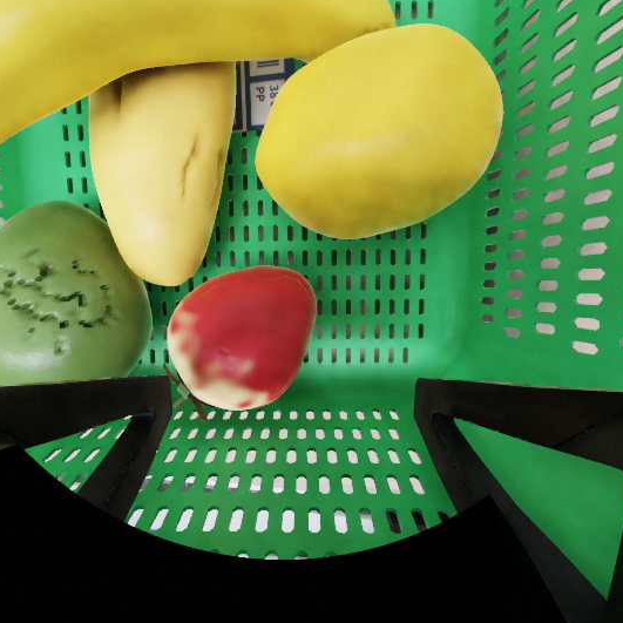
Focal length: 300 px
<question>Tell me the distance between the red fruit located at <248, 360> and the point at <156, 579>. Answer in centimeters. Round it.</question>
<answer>8 centimeters</answer>
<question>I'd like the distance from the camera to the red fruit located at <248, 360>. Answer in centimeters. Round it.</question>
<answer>10 centimeters</answer>
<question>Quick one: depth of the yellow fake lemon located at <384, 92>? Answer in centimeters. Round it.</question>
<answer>8 centimeters</answer>
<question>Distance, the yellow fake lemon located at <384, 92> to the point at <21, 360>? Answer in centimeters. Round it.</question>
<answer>13 centimeters</answer>
